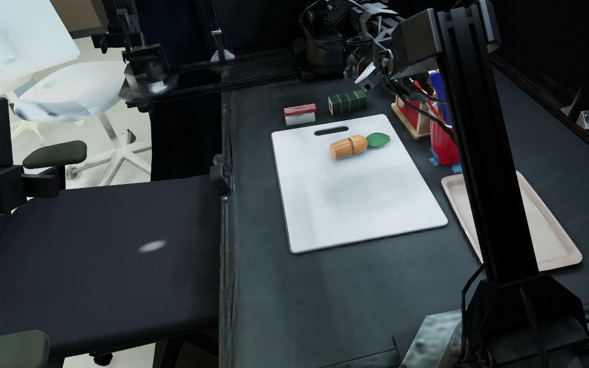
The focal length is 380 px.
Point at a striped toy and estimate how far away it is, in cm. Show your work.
Pixel: (291, 110)
Edges: (284, 112), (315, 107)
Apparent size = sqrt((315 - 284)**2 + (112 - 107)**2) = 31 px
True size ~ 7.6 cm
Distance = focal length * true size / apparent size = 380 * 7.6 / 31 = 93.2 cm
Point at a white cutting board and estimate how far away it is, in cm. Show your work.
Pixel: (368, 210)
Edges: (280, 193), (418, 170)
Apparent size = sqrt((418 - 280)**2 + (193 - 170)**2) = 140 px
True size ~ 27.8 cm
Distance = focal length * true size / apparent size = 380 * 27.8 / 140 = 75.5 cm
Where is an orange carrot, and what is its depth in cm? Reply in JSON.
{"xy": [375, 140], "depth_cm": 81.5}
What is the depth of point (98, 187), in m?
1.12
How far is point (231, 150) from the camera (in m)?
0.90
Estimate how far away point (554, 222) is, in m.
0.63
